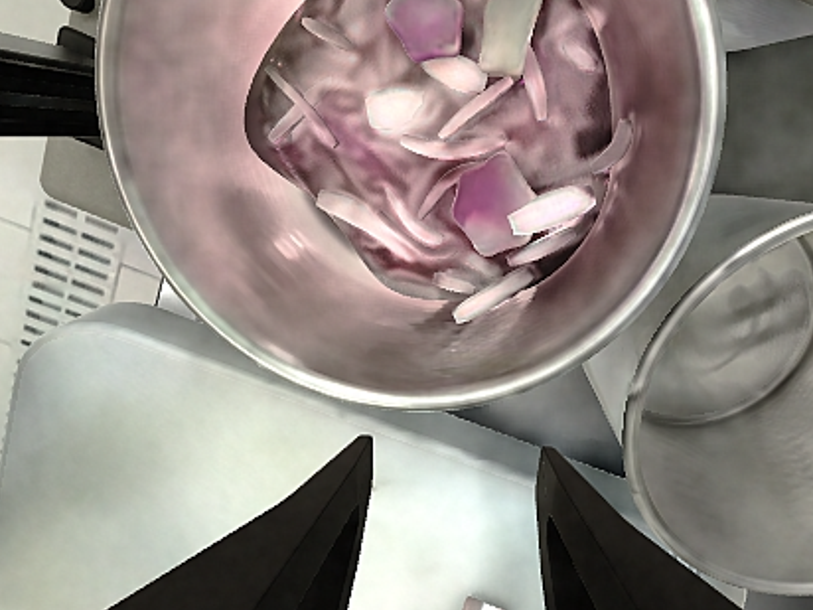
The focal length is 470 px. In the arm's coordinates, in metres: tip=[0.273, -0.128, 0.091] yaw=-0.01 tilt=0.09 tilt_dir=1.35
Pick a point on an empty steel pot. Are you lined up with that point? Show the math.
Empty steel pot: pixel (772, 431)
Spot straight below the gripper: (457, 306)
Offset right in the image ≈ 0.142 m
Offset up in the image ≈ -0.043 m
Image right, in the arm's axes = (cos(yaw), sin(yaw)) = (cos(-0.01), sin(-0.01)) = (1.000, -0.010)
Image up, in the arm's axes = (-sin(yaw), cos(yaw)) = (0.010, 1.000)
Move = offset right · image right + offset up · image up = 0.142 · (1.000, -0.010) + (-0.043) · (0.010, 1.000) = (0.142, -0.044) m
Target = tip + move = (0.273, -0.128) + (0.142, -0.044) = (0.415, -0.172) m
Length of the move = √(0.142² + (-0.044)²) = 0.149 m
Lined up (within 0.02 m)? 0.149 ≥ 0.02, so no
